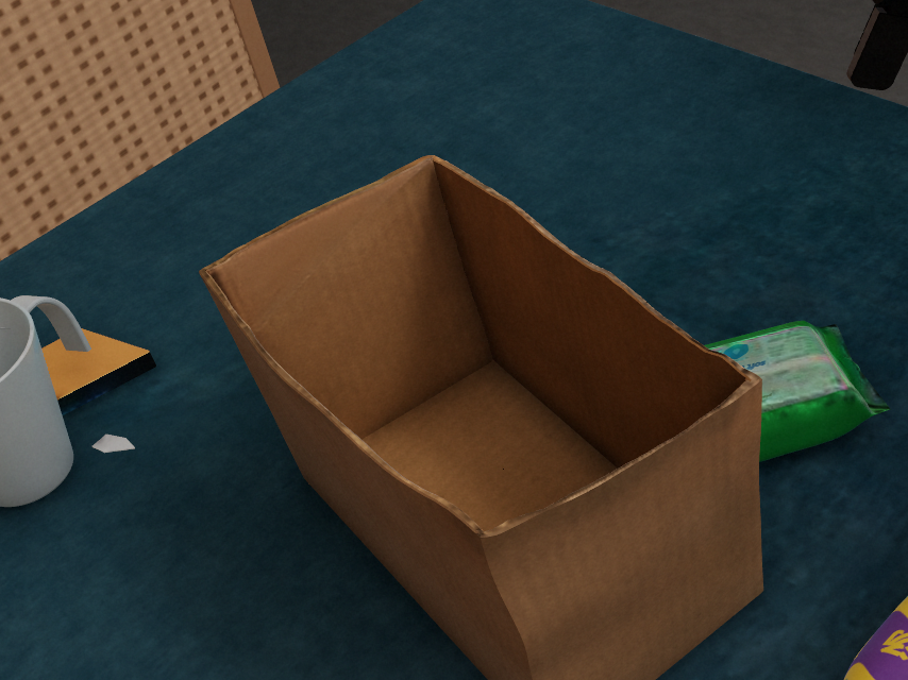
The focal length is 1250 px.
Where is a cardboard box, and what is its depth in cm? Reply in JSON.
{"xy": [412, 400], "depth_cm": 74.0}
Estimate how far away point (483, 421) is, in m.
0.73
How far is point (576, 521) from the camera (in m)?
0.49
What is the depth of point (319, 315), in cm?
67.0
